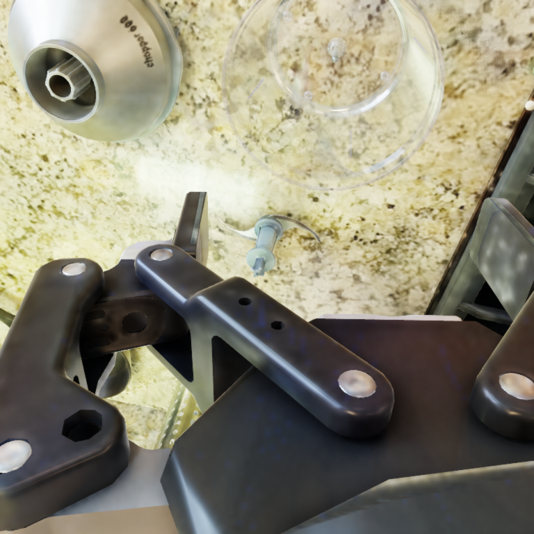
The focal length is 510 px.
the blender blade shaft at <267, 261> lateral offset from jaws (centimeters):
2.0 to the left
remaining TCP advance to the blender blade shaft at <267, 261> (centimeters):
23.4
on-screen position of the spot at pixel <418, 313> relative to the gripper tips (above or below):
below
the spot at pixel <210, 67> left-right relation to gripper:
left
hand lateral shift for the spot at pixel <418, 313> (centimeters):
14.5 to the right
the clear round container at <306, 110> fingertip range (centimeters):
26.6
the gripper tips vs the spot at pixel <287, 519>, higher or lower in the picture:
higher
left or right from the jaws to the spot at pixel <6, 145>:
left
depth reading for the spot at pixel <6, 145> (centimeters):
49.6
